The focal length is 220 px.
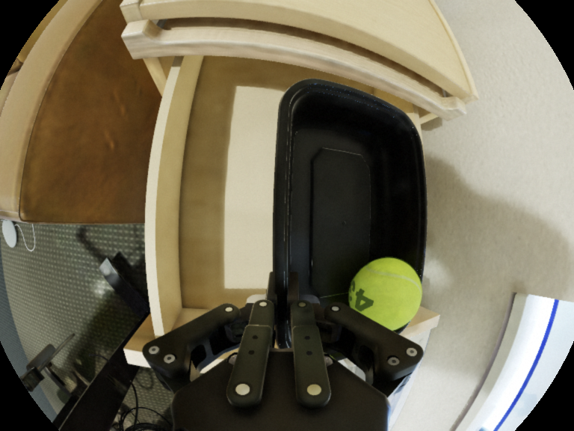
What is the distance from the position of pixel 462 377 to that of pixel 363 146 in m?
0.408

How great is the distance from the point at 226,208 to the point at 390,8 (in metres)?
0.321

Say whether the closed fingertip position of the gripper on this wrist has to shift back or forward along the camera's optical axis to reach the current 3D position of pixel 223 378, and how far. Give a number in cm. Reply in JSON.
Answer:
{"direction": "back", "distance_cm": 9.4}

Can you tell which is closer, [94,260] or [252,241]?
[252,241]

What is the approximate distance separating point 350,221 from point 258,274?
6.00 inches

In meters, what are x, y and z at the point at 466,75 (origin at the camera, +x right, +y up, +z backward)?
(0.230, 0.180, -0.166)

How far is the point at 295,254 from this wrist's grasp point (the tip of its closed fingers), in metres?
0.028

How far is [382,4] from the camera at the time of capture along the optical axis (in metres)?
0.136

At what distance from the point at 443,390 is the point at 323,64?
0.529 meters

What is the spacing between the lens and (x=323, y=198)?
0.594 feet

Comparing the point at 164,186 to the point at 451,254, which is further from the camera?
the point at 451,254

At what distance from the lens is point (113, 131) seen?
0.252 meters

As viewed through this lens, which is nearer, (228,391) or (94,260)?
(228,391)

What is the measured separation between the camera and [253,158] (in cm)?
28.2

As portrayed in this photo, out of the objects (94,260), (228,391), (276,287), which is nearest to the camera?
(228,391)

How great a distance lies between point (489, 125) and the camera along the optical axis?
0.214 m

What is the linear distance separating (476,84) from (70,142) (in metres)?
0.604

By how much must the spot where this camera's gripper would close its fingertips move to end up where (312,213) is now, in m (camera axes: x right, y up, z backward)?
(0.024, 0.054, -0.018)

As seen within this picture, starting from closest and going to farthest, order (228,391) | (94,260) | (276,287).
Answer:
(228,391)
(276,287)
(94,260)

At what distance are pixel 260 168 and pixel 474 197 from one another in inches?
13.40

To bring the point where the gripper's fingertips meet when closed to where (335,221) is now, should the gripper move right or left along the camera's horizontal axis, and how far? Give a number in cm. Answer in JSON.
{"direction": "right", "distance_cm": 4.4}

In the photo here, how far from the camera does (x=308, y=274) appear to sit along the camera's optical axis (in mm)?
180

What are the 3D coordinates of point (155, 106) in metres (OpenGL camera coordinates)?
(-0.319, 0.263, -0.408)

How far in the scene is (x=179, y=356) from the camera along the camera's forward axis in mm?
70

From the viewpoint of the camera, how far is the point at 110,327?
64.7 centimetres

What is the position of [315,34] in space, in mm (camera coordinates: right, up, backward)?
(27, 175, -157)

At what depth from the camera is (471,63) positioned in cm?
21.4
